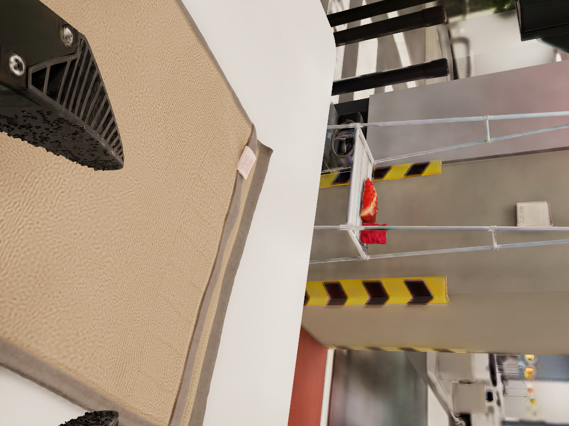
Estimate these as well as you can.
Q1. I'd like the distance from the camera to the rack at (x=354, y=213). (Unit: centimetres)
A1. 215.6 cm or so.

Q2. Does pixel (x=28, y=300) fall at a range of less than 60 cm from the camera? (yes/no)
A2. Yes

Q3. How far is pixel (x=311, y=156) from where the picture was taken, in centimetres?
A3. Roughly 74.3 cm from the viewpoint.

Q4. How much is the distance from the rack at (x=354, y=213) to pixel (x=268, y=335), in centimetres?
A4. Approximately 162.3 cm.

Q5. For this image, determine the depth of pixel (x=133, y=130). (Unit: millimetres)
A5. 379 mm from the camera.

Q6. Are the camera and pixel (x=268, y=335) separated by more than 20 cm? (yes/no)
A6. Yes

